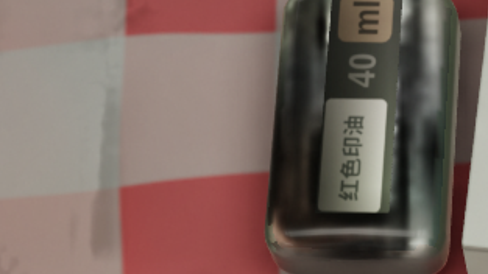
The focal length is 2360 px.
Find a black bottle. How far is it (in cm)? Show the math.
Location: (342, 201)
Opposite edges: (274, 118), (454, 128)
Apparent span = sqrt((454 - 274)**2 + (128 - 118)**2) = 180 px
Actual span ~ 4.5 cm
Depth = focal length * actual span / apparent span = 2360 * 4.5 / 180 = 59.0 cm
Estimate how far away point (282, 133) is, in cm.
58.6
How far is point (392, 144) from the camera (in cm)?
58.2
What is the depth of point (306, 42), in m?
0.594
